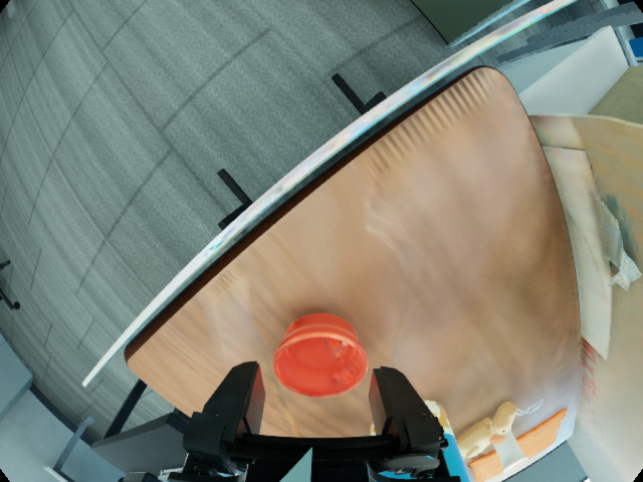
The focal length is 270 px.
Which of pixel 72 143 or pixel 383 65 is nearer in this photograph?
pixel 383 65

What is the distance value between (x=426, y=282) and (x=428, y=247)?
0.021 m

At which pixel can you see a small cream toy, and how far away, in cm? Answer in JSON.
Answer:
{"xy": [470, 445], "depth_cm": 17.5}

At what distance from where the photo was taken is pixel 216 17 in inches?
24.40

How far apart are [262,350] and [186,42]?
960 millimetres

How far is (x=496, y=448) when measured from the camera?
0.188 meters

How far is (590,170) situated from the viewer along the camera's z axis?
3.31 inches

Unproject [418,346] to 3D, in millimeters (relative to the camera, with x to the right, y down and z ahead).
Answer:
(61, 66, 154)

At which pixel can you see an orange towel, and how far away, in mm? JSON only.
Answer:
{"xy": [541, 443], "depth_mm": 229}

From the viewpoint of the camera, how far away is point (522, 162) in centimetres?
11.5

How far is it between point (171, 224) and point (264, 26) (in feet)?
2.394

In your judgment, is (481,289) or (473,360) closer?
(481,289)

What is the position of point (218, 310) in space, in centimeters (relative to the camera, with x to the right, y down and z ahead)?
(-5.9, 4.0, 14.5)

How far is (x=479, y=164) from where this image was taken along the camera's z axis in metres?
0.117

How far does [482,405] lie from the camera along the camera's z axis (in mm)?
182

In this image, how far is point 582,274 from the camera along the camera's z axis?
133mm

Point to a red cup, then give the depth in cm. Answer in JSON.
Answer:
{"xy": [312, 353], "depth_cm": 15.1}

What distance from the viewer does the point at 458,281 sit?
0.455ft

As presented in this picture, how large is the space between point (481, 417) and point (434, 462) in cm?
19.7

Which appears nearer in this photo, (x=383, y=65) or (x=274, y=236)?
(x=274, y=236)
